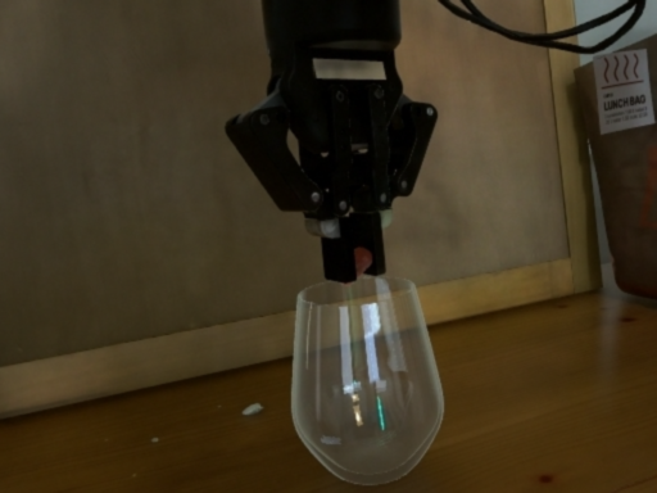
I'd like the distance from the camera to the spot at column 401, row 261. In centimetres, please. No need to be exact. Roughly 59 cm.
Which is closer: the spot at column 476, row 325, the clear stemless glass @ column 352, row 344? The clear stemless glass @ column 352, row 344.
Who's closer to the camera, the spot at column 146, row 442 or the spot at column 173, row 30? The spot at column 146, row 442.
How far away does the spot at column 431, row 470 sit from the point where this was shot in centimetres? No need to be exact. Roughly 33 cm.
